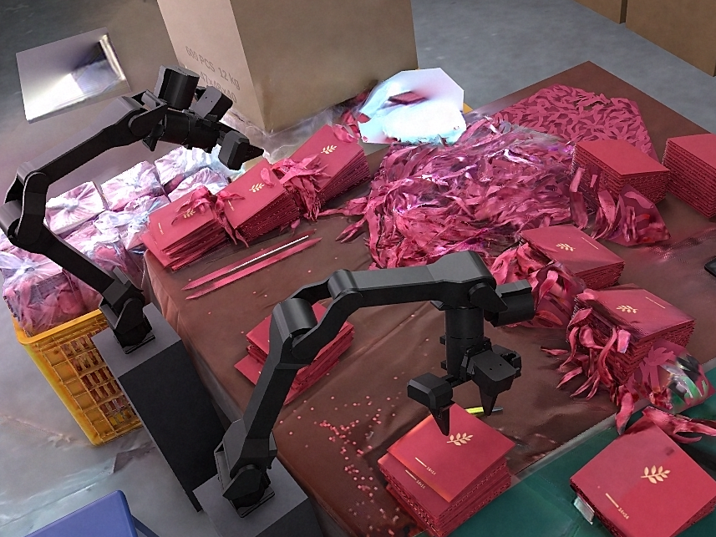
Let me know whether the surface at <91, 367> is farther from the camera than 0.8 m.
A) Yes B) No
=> A
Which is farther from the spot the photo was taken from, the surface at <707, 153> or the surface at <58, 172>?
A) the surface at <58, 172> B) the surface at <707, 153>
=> B
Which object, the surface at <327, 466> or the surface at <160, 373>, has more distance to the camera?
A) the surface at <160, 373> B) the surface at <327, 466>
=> A
